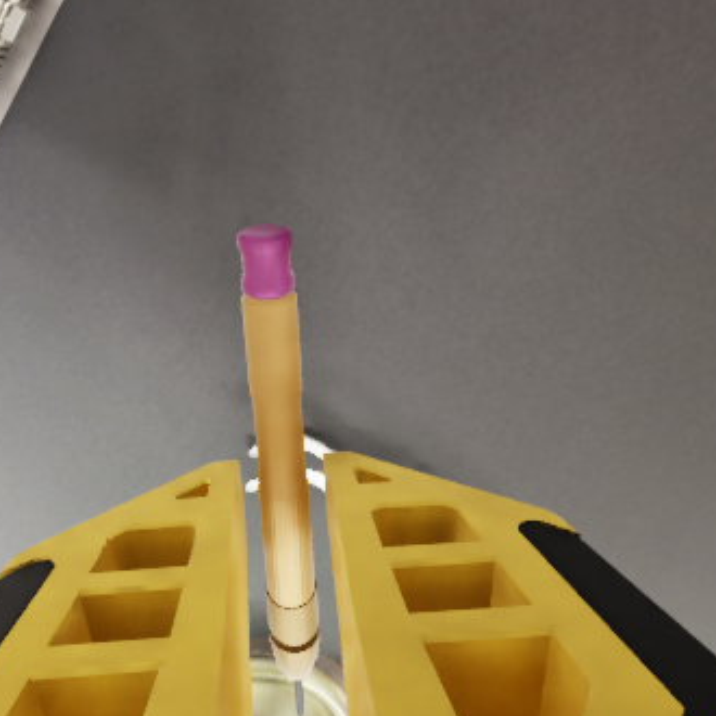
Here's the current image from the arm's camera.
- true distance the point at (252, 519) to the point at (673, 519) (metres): 0.112
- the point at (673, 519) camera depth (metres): 0.176
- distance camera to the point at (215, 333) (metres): 0.130
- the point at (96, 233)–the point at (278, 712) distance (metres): 0.141
